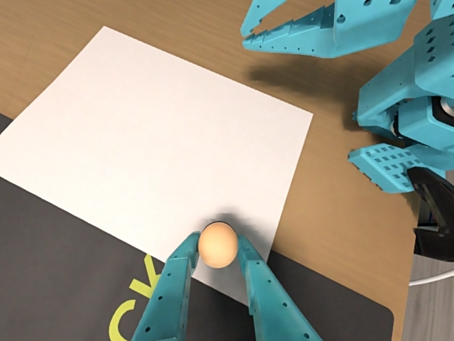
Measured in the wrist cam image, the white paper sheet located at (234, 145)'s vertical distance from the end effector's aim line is 2.0 inches up.
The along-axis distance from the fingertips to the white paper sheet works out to 3.2 inches.
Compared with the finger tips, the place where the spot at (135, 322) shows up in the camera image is lower.
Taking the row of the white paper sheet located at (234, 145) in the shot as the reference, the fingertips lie below it.
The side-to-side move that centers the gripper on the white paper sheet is 0.7 inches right.
